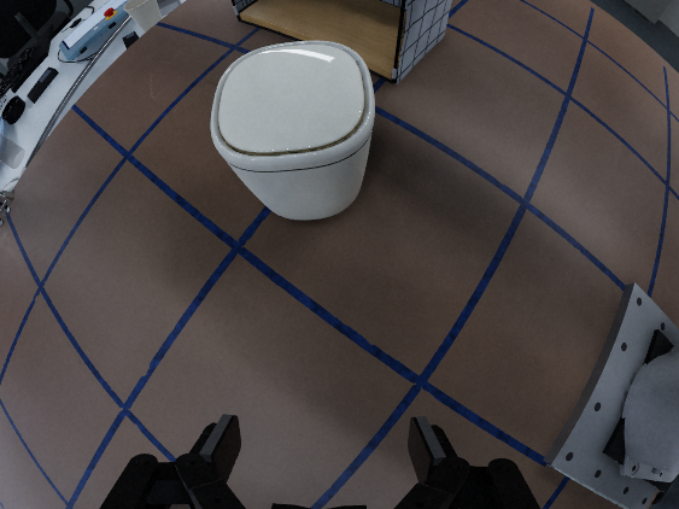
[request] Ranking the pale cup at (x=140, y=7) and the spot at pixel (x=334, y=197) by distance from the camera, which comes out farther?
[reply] pale cup at (x=140, y=7)
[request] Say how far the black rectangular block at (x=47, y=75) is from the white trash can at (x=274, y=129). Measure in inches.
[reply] 37.1
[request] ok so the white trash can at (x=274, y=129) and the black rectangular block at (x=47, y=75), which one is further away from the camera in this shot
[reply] black rectangular block
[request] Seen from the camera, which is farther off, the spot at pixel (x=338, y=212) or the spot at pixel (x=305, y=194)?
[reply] spot at pixel (x=338, y=212)
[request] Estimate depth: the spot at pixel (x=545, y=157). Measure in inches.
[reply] 14.3
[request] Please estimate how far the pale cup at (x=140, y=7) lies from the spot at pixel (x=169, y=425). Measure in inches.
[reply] 32.2
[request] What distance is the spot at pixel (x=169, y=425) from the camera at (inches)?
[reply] 11.8
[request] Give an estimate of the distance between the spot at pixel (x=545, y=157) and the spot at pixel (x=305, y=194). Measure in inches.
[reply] 12.8
